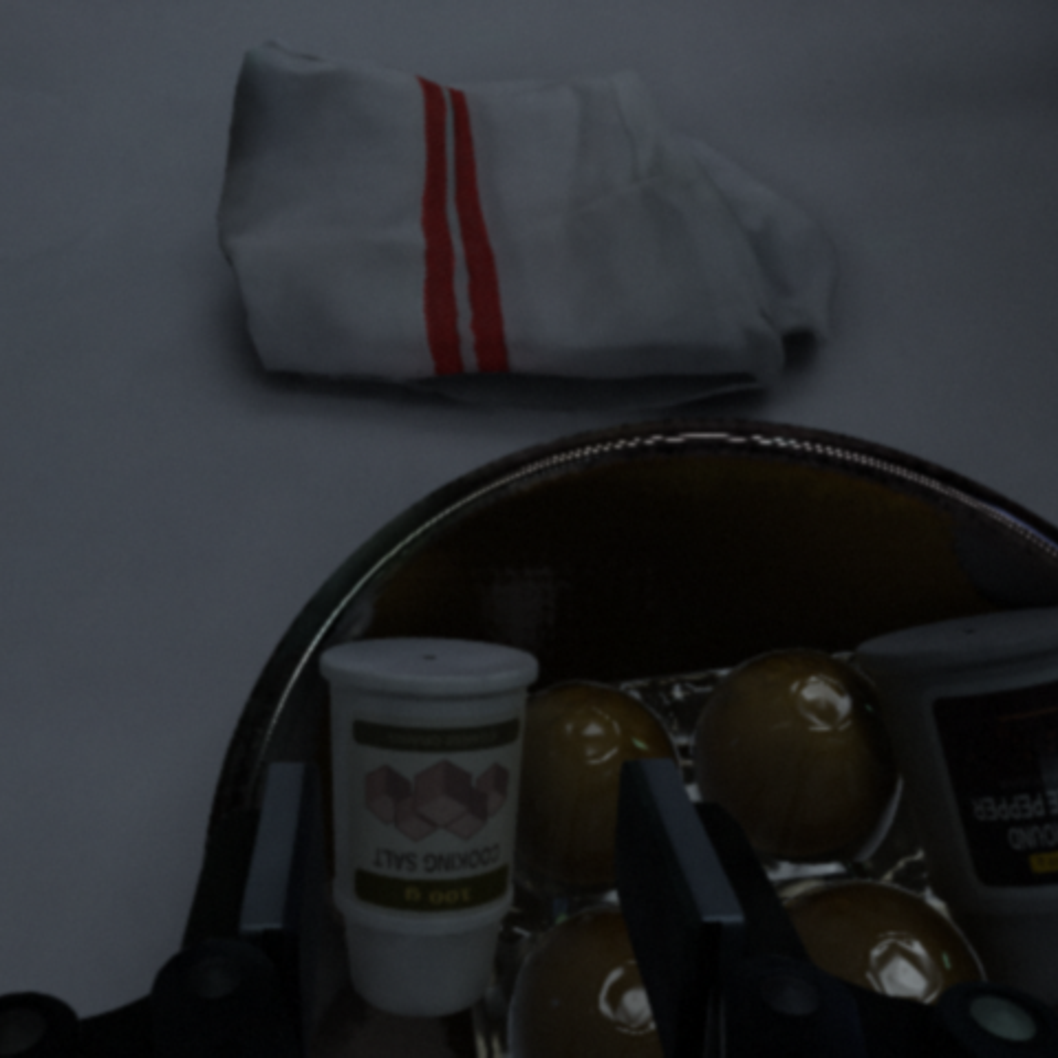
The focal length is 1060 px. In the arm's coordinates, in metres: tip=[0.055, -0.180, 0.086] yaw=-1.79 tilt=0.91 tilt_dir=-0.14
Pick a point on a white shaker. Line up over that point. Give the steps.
White shaker: at (426, 858)
Where the gripper would land: (501, 951)
Error right in the image ≈ -0.012 m
Error up in the image ≈ 0.009 m
Image right, in the arm's axes = (cos(yaw), sin(yaw)) = (cos(-1.79), sin(-1.79)) = (-0.217, -0.976)
Image up, in the arm's axes = (-sin(yaw), cos(yaw)) = (0.976, -0.217)
Move = error right × image right + error up × image up = -0.012 × (-0.217, -0.976) + 0.009 × (0.976, -0.217) = (0.011, 0.010) m
Goal = tip + move = (0.055, -0.180) + (0.011, 0.010) = (0.066, -0.170) m
Length of the move = √(0.011² + 0.010²) = 0.015 m
Lined up to begin with (within 0.02 m)? 0.015 < 0.02, so yes
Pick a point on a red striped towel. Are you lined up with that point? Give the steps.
Red striped towel: at (397, 241)
Where the gripper would land: (501, 951)
Error right in the image ≈ -0.025 m
Error up in the image ≈ 0.224 m
Image right, in the arm's axes = (cos(yaw), sin(yaw)) = (cos(-1.79), sin(-1.79)) = (-0.217, -0.976)
Image up, in the arm's axes = (-sin(yaw), cos(yaw)) = (0.976, -0.217)
Move = error right × image right + error up × image up = -0.025 × (-0.217, -0.976) + 0.224 × (0.976, -0.217) = (0.224, -0.024) m
Goal = tip + move = (0.055, -0.180) + (0.224, -0.024) = (0.279, -0.204) m
Length of the move = √(0.224² + (-0.024)²) = 0.225 m
Lined up (within 0.02 m)? 0.225 ≥ 0.02, so no
